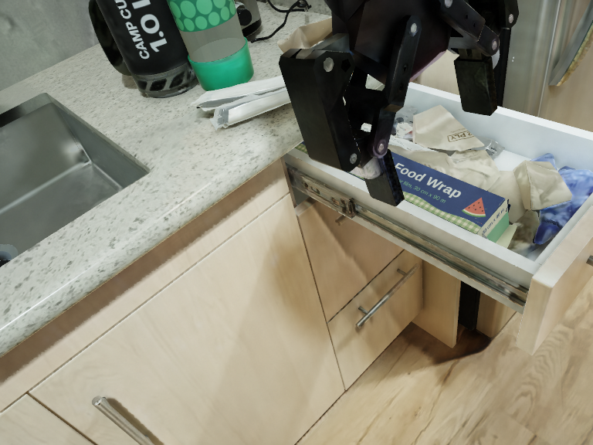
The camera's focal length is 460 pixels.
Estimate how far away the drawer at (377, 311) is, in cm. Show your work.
Real span: about 27.8 cm
Endpoints: (335, 357), (422, 264)
Apparent span = sqrt((422 - 335)^2 + (357 - 264)^2) = 127 px
Distance from the camera = focal length * real span / apparent span = 460 * 27.8 / 127 = 100.7 cm
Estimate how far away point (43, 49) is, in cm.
88.8
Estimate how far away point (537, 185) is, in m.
0.57
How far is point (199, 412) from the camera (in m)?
0.75
